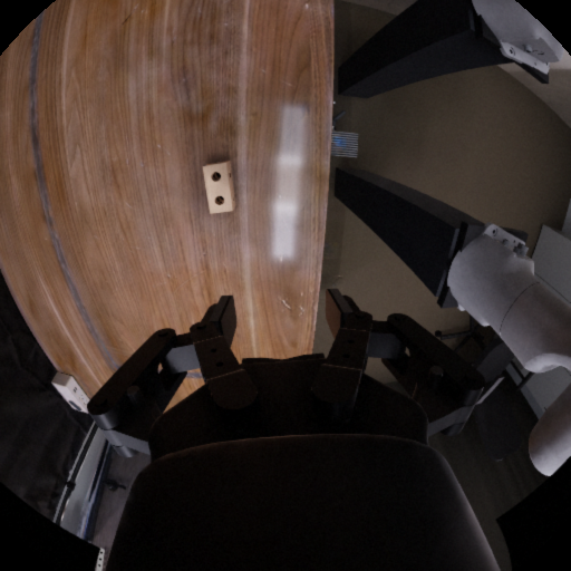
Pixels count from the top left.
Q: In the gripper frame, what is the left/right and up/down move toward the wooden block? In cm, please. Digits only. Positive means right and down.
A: (-7.3, -8.2)
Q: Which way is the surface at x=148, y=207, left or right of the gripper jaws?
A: left
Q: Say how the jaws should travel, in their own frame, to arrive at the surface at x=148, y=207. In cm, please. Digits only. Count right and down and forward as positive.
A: (-18.2, -6.4, 19.3)
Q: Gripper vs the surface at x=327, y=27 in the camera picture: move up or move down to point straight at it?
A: up
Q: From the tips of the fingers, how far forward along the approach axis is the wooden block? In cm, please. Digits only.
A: 16.0
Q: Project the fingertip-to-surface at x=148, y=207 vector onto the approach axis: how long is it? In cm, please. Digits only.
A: 19.3
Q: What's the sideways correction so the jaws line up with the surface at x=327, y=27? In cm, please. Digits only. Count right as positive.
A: 6.2
